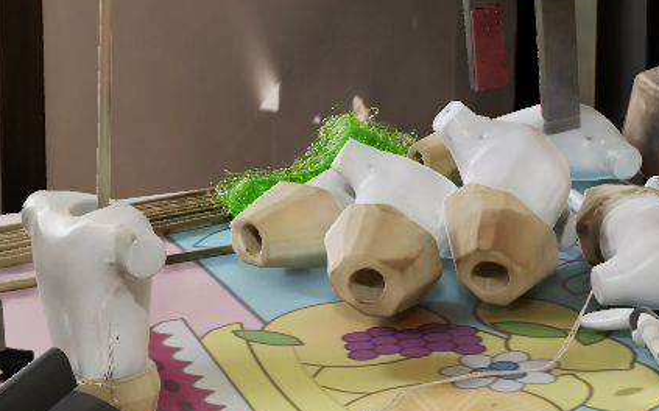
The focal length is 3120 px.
From where this photo was taken, how far away is the spot at pixel 114,61? I need it in centimetres. A rough figure will do.
Around 204 centimeters.
what depth is the spot at pixel 493,405 at
I need it in centimetres. A rough figure will do.
120 centimeters.
Say the depth of the white torso near 503,193. I need it in centimetres. A rough figure will do.
Roughly 132 centimeters.
Figure out whether the spot at pixel 455,5 or the spot at pixel 631,207 is nearer the camera.
The spot at pixel 631,207 is the nearer one.
How far is the spot at pixel 634,361 away from the white torso near 503,193? I need it in centimetres. A rough figure will do.
approx 11 centimeters
depth from camera for the spot at pixel 634,361
I need it in centimetres. A rough figure will do.
About 124 centimeters.
